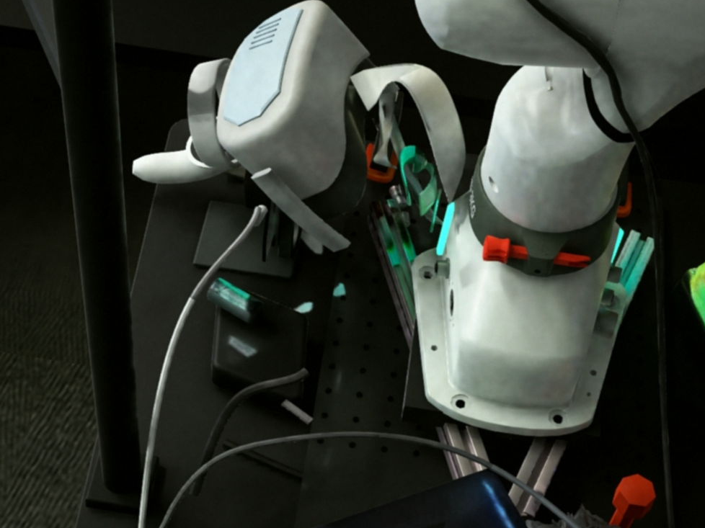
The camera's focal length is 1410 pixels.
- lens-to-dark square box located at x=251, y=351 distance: 120.0 cm
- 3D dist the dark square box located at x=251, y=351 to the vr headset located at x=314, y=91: 23.5 cm
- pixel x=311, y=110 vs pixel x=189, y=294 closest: pixel x=311, y=110
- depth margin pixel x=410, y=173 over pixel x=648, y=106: 30.4 cm
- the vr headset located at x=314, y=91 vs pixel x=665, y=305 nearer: the vr headset located at x=314, y=91
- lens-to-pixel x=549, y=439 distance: 115.6 cm
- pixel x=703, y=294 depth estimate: 124.5 cm
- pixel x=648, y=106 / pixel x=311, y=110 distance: 26.7 cm
